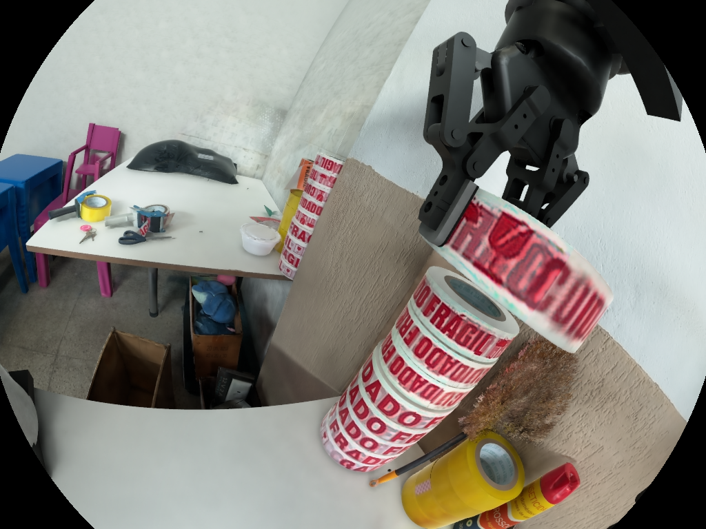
When pixel (74, 211) and the yellow tape roll located at (474, 481) are compared by distance to the camera, the closer is the yellow tape roll located at (474, 481).
The brown duster located at (510, 397) is at a depth of 28.3 centimetres.
The camera sees the black parcel located at (194, 161) at a depth of 120.9 centimetres.
